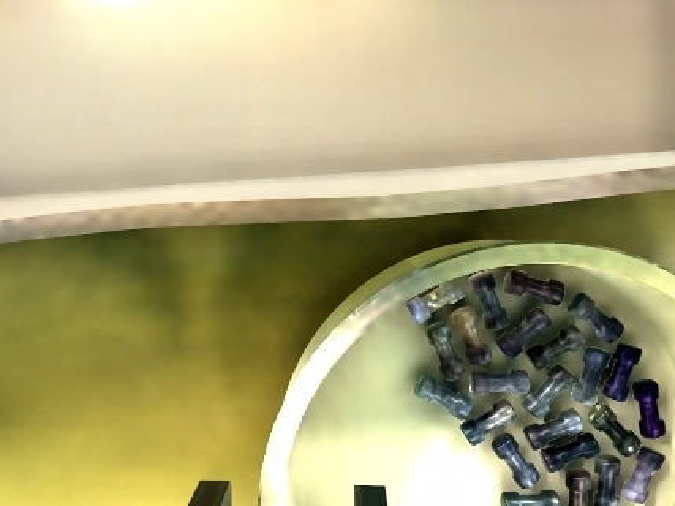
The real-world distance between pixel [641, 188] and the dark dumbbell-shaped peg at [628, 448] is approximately four inches.
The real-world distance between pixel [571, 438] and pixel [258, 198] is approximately five inches.
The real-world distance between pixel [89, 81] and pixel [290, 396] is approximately four inches.
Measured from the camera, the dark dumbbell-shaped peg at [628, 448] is eight inches away.
